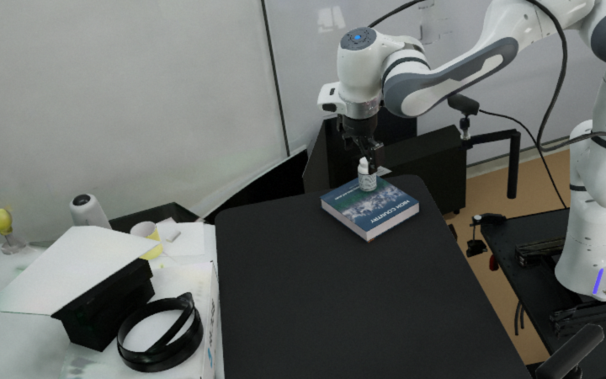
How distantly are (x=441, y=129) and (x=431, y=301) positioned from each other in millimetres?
1398

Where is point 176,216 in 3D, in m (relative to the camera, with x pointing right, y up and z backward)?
(-0.484, -0.101, -2.499)

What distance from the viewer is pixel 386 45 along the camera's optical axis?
1.252 metres

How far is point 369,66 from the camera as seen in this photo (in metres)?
1.254

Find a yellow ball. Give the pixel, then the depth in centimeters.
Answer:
(2,216), 207.7 centimeters

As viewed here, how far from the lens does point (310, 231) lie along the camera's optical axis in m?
2.008

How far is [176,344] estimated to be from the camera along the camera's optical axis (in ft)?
4.924

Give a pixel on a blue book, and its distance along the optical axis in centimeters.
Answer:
(358,213), 197.8 centimeters

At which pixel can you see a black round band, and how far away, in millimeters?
(168, 353), 1499 millimeters

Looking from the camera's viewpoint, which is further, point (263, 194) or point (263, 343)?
point (263, 194)

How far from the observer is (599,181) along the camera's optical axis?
1327mm

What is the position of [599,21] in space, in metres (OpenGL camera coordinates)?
(0.533, 0.302, -1.169)

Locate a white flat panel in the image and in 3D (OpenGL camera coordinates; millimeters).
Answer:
[28,292], at (-665, -250, -1584)

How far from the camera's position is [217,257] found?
1963 millimetres

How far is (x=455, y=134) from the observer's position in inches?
114.32

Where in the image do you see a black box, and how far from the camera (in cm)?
(136, 274), 162.0 cm

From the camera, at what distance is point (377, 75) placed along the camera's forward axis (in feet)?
4.215

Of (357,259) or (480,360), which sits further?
(357,259)

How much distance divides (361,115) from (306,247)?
69.4 cm

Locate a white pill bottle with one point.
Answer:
[368,184]

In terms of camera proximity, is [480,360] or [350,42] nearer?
[350,42]

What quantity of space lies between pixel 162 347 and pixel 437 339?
0.659 meters

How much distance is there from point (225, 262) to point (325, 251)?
0.973 feet
